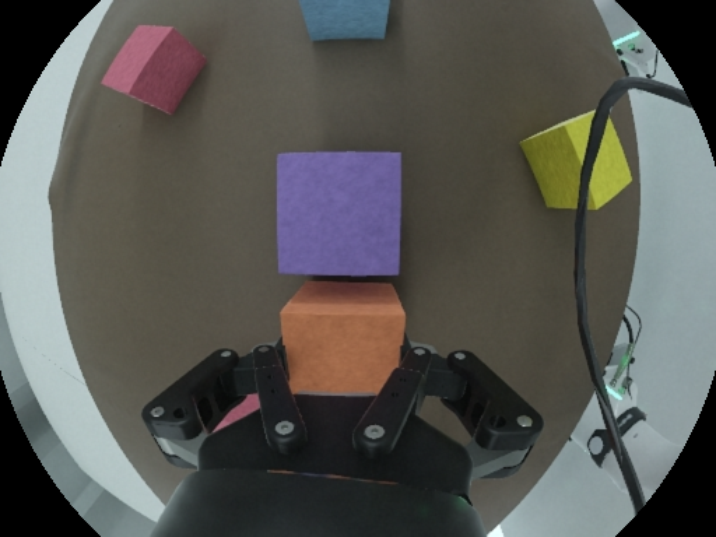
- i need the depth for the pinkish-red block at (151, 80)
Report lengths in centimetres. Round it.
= 11
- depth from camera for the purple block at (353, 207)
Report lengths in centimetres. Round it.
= 12
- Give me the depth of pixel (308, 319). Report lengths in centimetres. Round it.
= 12
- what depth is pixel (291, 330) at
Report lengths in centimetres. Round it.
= 12
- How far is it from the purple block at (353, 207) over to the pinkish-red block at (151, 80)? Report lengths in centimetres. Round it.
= 20
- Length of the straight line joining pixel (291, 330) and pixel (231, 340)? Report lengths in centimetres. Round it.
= 12
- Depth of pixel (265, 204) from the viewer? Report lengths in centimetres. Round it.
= 18
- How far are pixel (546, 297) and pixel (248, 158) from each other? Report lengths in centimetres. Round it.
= 29
